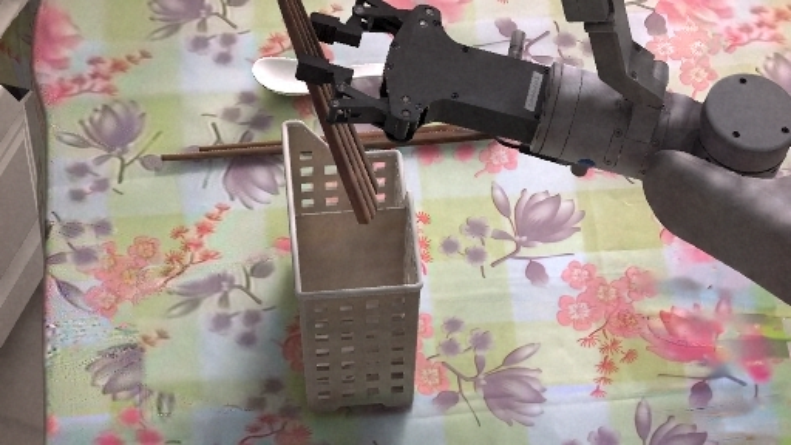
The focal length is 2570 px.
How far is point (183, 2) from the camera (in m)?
2.076
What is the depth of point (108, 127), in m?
1.997
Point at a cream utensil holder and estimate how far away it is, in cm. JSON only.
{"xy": [380, 261], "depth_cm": 182.3}
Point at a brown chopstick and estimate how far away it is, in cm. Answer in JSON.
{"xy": [334, 149], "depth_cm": 162.9}
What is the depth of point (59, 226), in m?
1.940
